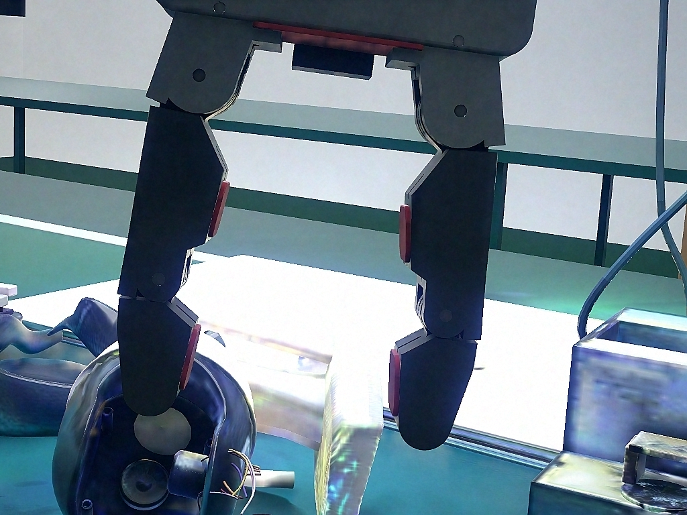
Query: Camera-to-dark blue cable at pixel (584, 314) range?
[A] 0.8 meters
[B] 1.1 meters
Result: [A]
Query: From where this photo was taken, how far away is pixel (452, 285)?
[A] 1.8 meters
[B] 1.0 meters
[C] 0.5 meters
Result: [C]
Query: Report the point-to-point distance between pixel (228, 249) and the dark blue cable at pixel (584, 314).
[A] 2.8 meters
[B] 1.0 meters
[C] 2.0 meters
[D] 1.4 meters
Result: [B]
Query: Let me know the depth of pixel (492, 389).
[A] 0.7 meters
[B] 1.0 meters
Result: [B]
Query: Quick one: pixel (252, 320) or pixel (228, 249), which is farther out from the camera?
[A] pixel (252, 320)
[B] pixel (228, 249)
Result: [B]
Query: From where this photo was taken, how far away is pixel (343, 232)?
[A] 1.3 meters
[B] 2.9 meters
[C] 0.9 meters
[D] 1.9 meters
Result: [D]
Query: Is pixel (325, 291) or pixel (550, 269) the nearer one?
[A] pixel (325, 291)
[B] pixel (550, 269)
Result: [A]
